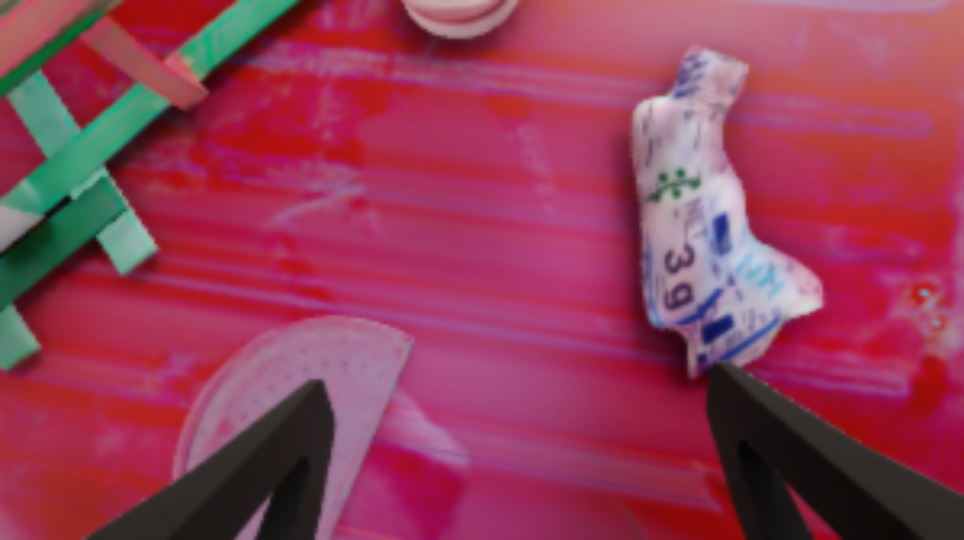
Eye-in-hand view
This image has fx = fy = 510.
the small white packet at <686, 220> side-to-side offset relative to the gripper: Right by 4.9 centimetres.
the pale pink tape roll at <473, 4> left/right from fingers: Left by 1.1 centimetres.
fingertip distance (the surface at <776, 371>): 9.4 centimetres.
